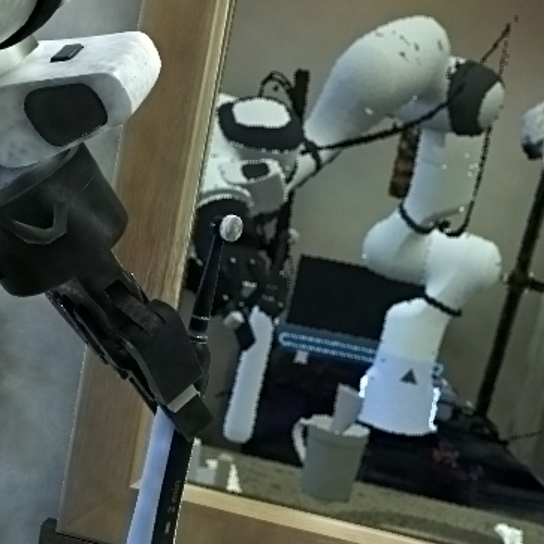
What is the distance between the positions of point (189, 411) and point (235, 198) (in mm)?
230

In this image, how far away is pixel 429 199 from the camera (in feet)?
1.88

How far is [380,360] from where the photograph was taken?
0.58m

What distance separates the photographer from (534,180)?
564 mm

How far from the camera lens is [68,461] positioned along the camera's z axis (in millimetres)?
605

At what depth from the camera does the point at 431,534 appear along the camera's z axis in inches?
22.87

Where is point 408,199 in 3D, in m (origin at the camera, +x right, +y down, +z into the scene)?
(0.107, -0.056, 0.576)

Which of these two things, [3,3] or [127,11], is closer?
[3,3]

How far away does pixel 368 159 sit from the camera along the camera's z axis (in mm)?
579

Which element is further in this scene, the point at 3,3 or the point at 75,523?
the point at 75,523

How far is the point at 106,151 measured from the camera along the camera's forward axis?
61.0 cm

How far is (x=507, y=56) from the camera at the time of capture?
1.850 ft

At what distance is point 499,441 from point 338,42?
1.116 feet

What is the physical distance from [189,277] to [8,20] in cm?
37.7

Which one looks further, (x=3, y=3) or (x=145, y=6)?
(x=145, y=6)

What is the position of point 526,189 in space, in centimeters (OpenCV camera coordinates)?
(19.5, -6.2, 56.4)

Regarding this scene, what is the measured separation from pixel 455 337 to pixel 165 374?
0.967 ft
